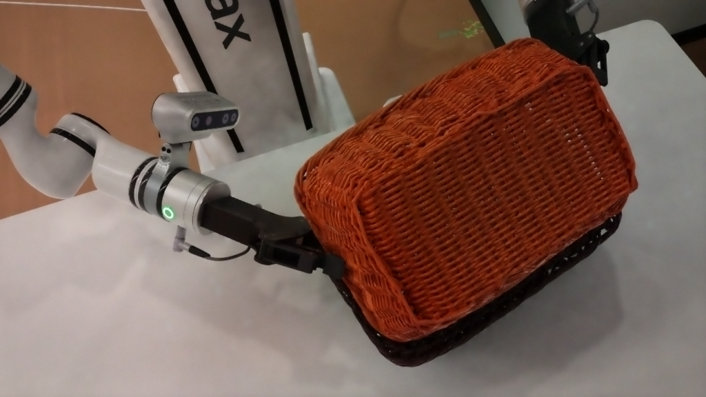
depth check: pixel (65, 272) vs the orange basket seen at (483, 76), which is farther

Pixel (65, 272).

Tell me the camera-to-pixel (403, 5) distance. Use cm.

195.1 cm.

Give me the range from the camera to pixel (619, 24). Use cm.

158.6 cm.

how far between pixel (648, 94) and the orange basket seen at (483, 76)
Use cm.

38.6 cm.

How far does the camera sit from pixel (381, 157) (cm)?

47.5 cm.

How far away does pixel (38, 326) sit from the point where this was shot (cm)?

70.7 cm.

